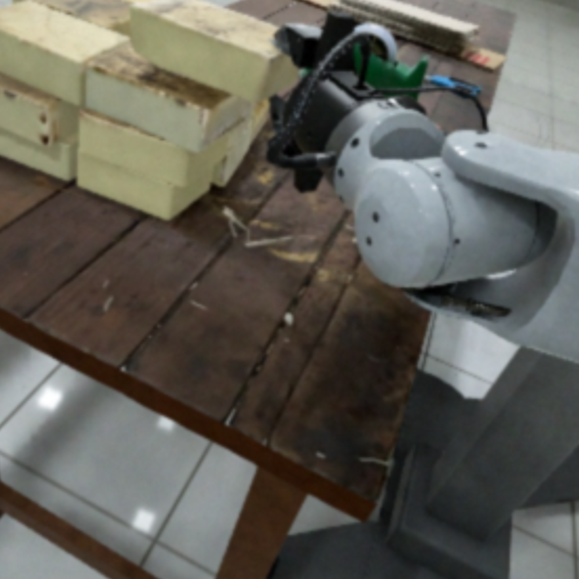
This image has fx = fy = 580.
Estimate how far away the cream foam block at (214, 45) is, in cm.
53.8
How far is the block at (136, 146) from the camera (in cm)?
61.8
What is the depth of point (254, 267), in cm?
60.2
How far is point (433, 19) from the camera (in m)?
1.295
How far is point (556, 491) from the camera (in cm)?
128.8
